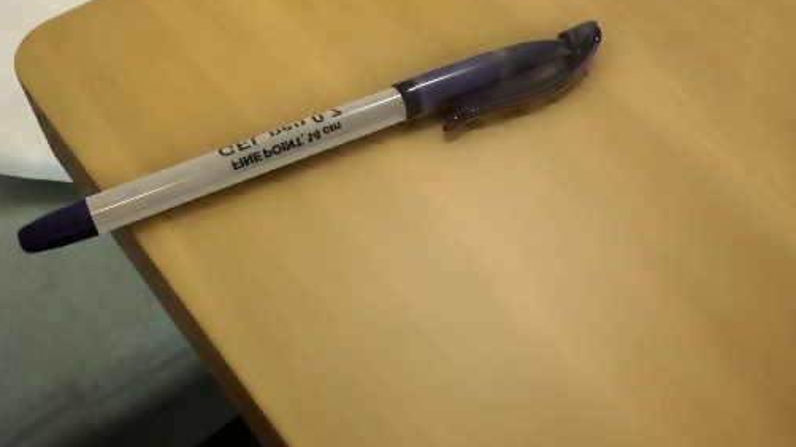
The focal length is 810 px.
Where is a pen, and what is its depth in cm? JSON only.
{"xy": [67, 225], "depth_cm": 16.6}
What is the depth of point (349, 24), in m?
0.213
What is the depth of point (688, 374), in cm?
16.3
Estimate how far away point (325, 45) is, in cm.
20.8
